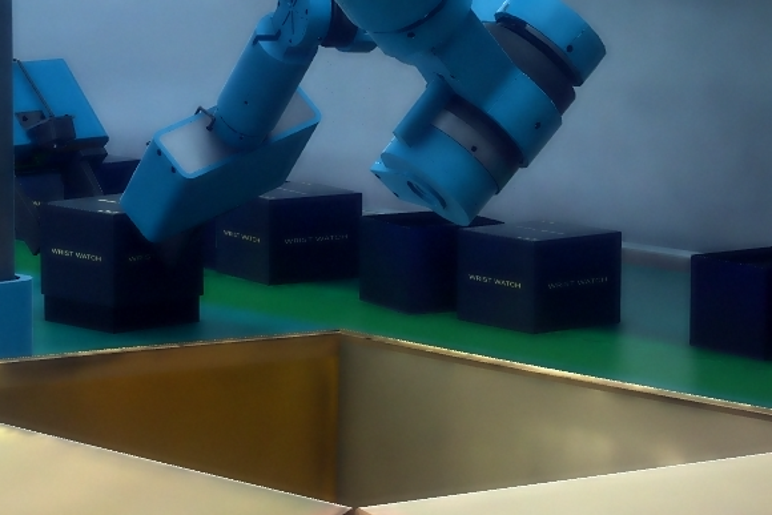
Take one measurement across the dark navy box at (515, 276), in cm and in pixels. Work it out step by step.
True span ≈ 12.9 cm
Edges: (457, 276), (621, 276)
Span in the image = 621 − 457 = 164 px
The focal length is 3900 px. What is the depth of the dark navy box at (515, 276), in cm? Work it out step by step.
Distance from the camera = focal length × true span / span in the image = 3900 × 12.9 / 164 = 306.8 cm
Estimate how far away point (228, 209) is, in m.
2.97
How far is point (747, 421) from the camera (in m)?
2.28
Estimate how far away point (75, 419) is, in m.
2.44
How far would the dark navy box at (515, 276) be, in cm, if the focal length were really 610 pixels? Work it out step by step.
Distance from the camera = focal length × true span / span in the image = 610 × 12.9 / 164 = 48.0 cm
